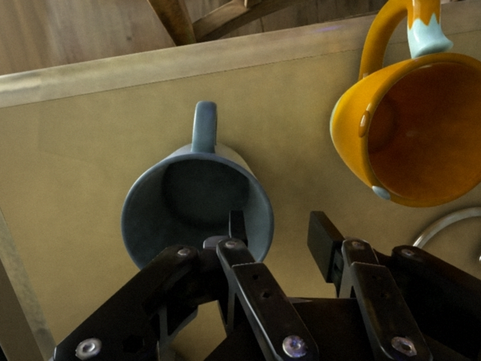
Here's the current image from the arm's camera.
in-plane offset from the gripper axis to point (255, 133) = 0.2 cm left; 3.8 cm up
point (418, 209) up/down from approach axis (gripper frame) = 3.4 cm down
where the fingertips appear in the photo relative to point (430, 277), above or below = Above
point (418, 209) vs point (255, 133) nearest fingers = Point (255, 133)
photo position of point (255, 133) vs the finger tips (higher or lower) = Higher
